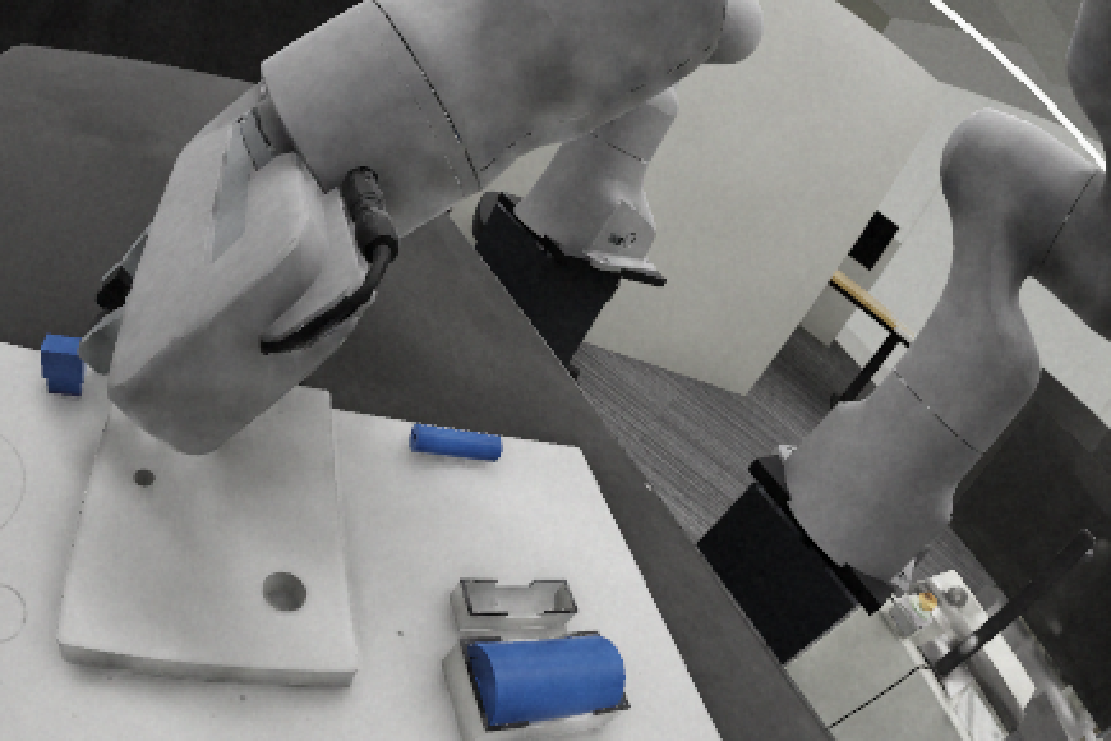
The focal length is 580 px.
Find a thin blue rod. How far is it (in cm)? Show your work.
Pixel: (458, 445)
Opposite edges: (409, 437), (502, 450)
Apparent span = √((502 - 409)² + (450 - 437)²) = 94 px
True span ≈ 5.2 cm
Depth = focal length × true span / apparent span = 580 × 5.2 / 94 = 32.1 cm
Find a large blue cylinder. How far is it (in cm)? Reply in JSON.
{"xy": [506, 668], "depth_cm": 18.5}
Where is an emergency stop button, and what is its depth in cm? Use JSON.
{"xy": [918, 614], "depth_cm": 81.3}
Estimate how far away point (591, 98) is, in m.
0.186
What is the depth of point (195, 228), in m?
0.162
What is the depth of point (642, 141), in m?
0.654
